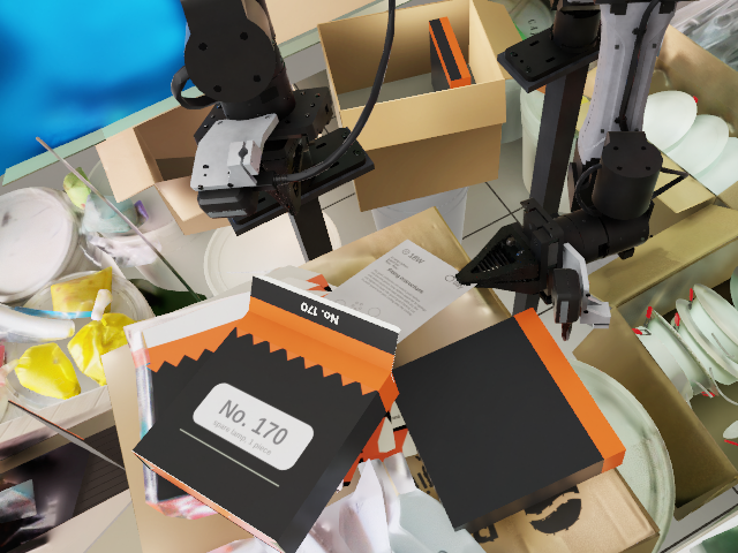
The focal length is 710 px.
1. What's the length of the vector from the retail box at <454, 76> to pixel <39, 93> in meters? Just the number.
0.79
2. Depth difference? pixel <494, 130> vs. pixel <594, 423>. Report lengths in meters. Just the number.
0.78
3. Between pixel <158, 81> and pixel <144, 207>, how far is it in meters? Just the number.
0.37
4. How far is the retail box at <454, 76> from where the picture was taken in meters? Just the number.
1.38
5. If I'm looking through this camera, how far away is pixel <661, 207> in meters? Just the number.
1.37
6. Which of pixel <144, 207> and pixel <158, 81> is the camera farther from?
pixel <144, 207>
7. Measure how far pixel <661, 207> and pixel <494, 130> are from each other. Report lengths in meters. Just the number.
0.36
